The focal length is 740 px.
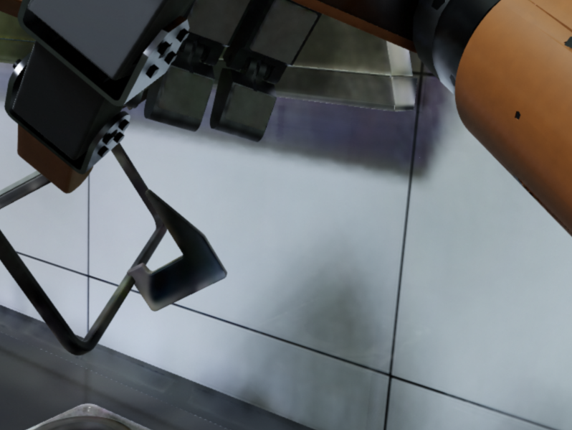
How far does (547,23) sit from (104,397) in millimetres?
762

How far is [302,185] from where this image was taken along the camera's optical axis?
0.772 m

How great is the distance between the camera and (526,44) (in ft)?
0.540

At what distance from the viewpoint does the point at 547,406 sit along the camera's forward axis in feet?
2.149

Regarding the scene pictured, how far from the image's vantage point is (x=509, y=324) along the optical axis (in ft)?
2.178

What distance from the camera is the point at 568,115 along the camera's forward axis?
0.150 m

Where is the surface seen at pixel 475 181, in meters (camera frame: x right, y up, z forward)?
(0.172, 0.030, 0.663)

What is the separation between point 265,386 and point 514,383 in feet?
0.960

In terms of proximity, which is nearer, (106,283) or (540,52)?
(540,52)

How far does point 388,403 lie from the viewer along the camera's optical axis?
2.466 feet

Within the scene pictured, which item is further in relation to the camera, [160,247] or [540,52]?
[160,247]

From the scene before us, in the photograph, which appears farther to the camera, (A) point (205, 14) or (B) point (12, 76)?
(A) point (205, 14)

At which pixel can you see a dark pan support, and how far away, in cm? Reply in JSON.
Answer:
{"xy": [180, 280], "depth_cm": 45.0}

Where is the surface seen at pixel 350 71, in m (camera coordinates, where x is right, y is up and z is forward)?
(0.056, 0.124, 0.636)

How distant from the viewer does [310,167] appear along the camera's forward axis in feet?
2.502

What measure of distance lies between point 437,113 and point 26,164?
61.0 centimetres

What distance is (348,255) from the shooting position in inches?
29.63
